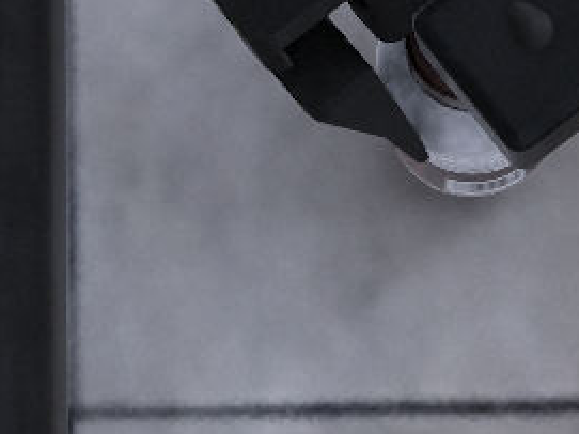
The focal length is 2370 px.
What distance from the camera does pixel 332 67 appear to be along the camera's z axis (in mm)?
611

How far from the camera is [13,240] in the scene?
673mm

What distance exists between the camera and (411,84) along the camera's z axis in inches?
25.75

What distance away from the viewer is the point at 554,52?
0.535 m

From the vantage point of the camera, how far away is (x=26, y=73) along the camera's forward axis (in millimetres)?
682

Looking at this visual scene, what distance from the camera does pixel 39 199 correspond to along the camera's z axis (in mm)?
682

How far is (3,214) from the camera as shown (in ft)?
2.203

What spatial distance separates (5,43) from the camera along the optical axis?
678mm

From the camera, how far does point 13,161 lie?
0.676 m
